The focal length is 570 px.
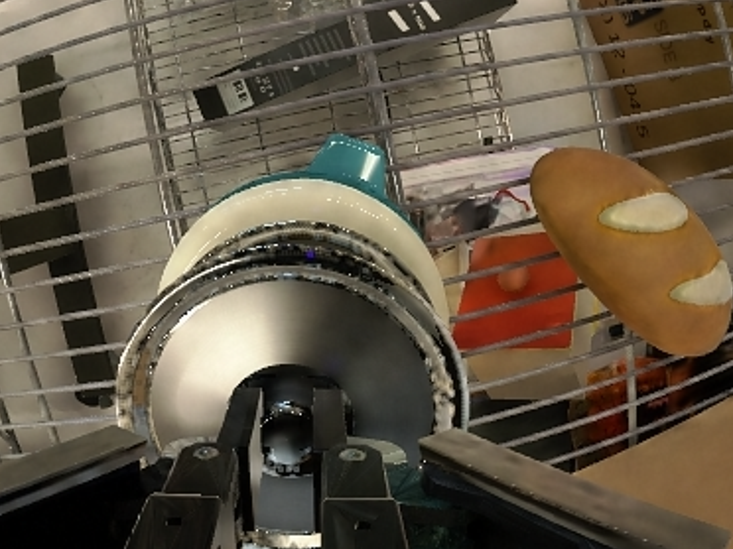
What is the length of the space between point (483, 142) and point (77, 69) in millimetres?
730

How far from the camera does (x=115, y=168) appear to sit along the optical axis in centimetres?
93.8

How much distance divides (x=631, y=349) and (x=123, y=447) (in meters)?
0.286

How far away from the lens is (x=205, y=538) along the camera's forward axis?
71 mm

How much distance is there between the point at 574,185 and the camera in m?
0.236

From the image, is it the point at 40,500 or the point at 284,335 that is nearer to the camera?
the point at 40,500

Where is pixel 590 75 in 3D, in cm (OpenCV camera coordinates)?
(12.1, -10.2, 27.3)

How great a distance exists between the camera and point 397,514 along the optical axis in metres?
0.079

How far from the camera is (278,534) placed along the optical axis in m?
0.163

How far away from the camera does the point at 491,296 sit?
19.29 inches

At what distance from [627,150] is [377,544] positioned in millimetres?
1096

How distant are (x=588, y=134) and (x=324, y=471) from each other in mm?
1033

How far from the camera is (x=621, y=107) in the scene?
98.3 centimetres

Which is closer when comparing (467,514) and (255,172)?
(467,514)

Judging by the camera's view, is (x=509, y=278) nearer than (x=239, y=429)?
No

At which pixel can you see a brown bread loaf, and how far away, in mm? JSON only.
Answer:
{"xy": [576, 189], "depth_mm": 235}

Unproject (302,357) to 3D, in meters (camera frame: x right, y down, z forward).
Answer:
(-0.017, 0.022, 0.148)

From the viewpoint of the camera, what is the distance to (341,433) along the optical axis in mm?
122
